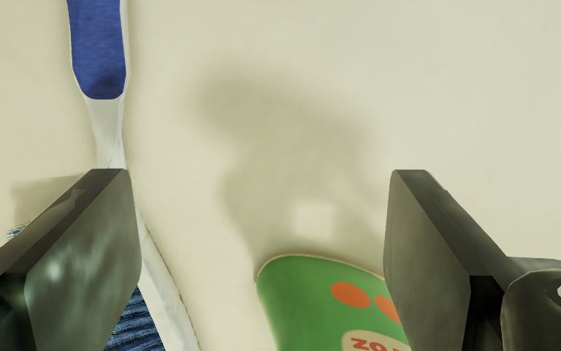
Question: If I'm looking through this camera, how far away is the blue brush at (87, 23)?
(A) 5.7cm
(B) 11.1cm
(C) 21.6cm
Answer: C

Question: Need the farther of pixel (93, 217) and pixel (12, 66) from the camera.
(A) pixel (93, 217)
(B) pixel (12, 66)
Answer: B

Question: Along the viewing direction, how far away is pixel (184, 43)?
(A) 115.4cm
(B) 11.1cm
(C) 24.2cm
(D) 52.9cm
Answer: C

